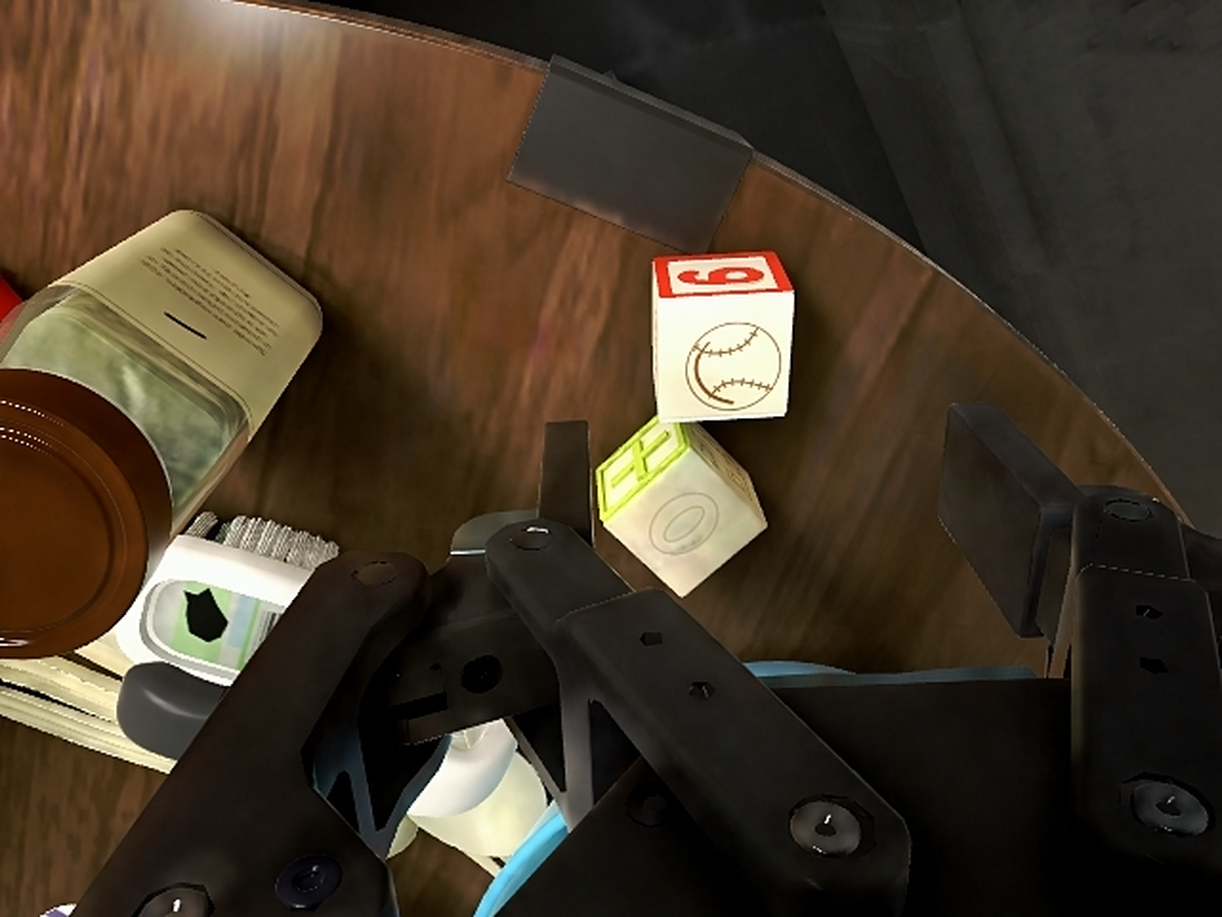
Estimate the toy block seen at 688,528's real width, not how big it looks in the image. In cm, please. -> 4.1 centimetres.
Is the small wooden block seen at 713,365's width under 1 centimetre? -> Nope.
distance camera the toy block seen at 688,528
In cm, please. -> 24.2 centimetres.
